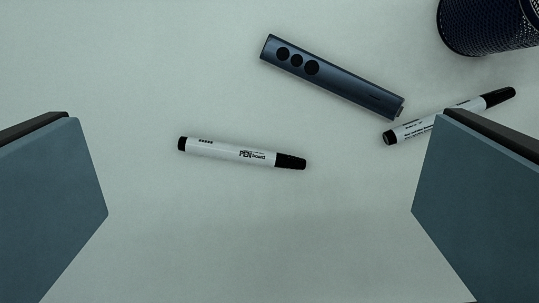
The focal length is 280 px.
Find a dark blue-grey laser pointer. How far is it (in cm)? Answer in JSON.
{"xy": [320, 73], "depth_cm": 27.3}
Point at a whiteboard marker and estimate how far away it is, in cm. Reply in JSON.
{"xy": [235, 155], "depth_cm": 28.5}
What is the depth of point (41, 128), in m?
0.06
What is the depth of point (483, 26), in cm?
22.6
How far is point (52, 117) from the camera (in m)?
0.06
